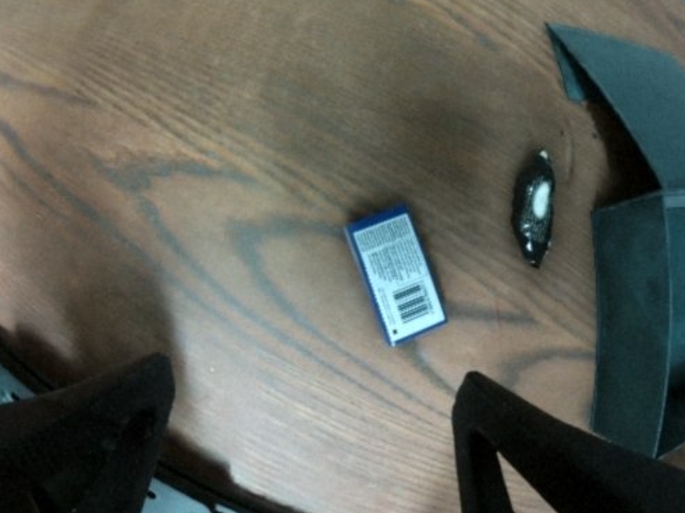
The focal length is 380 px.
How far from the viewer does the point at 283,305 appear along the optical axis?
0.237m

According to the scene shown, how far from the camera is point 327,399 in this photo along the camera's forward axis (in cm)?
23.7

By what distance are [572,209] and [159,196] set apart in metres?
0.301

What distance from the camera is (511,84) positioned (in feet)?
0.842

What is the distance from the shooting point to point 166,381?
86 mm

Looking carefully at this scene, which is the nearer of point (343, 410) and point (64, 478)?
point (64, 478)

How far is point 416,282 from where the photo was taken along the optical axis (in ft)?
0.724

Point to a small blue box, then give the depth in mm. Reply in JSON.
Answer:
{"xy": [389, 263], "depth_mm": 219}

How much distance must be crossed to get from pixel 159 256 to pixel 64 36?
8.73 inches

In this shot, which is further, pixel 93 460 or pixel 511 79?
pixel 511 79

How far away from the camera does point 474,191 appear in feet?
0.821

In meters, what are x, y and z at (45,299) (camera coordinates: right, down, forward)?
(-0.217, 0.037, 0.221)

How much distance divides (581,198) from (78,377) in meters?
0.402

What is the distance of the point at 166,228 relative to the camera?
231 mm

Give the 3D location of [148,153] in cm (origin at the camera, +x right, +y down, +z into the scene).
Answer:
(-13.3, -7.0, 23.1)

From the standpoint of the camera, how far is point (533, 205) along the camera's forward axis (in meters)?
0.238

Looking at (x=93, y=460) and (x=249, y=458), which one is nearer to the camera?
(x=93, y=460)

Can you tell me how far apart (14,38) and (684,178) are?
1.853ft

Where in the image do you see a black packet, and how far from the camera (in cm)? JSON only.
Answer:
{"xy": [531, 225], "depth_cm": 23.7}
